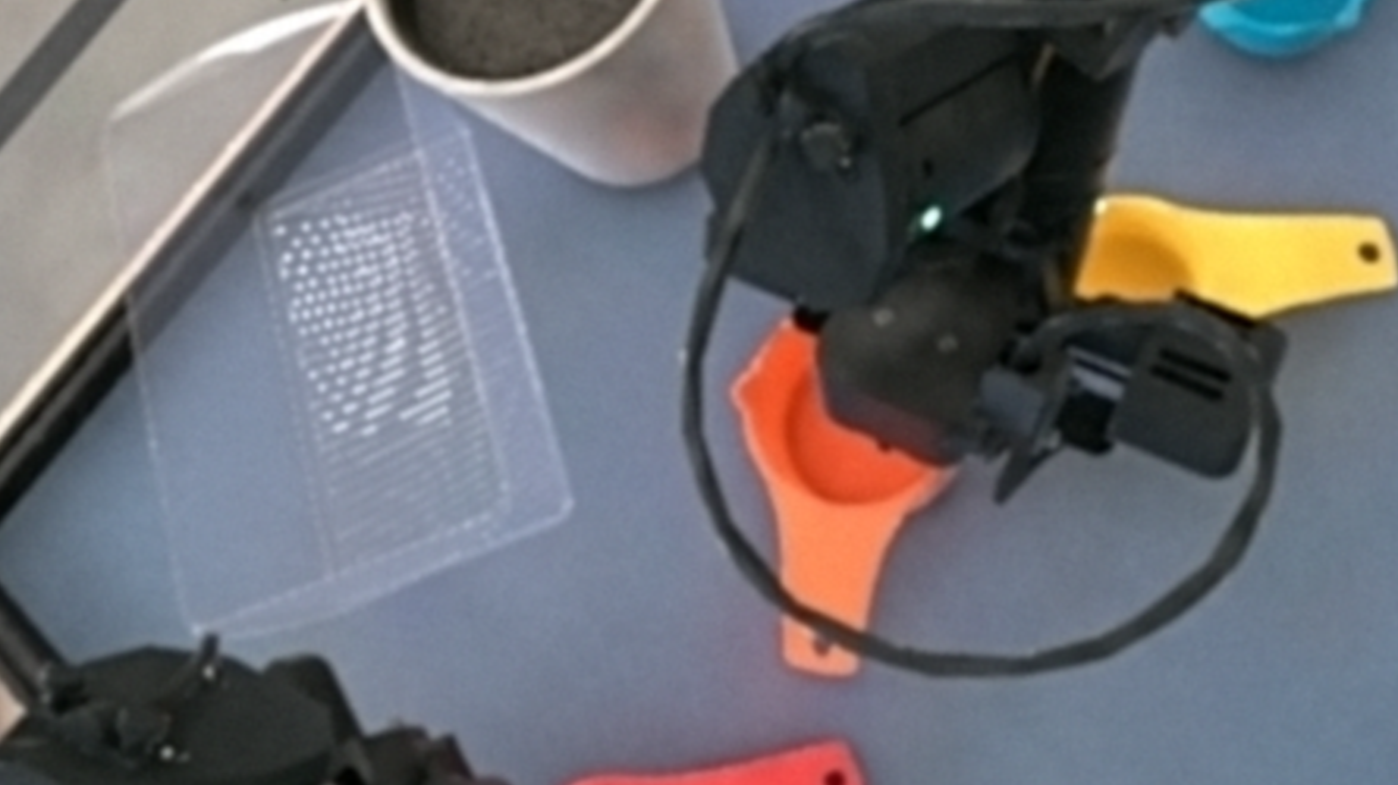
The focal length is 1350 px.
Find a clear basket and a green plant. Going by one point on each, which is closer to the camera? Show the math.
Clear basket: at (259, 221), depth ≈ 65.9 cm
Green plant: at (573, 51), depth ≈ 50.9 cm
Depths: 50.9 < 65.9
Closer: green plant
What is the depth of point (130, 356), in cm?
65.6
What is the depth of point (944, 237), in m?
0.392
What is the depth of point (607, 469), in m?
0.586
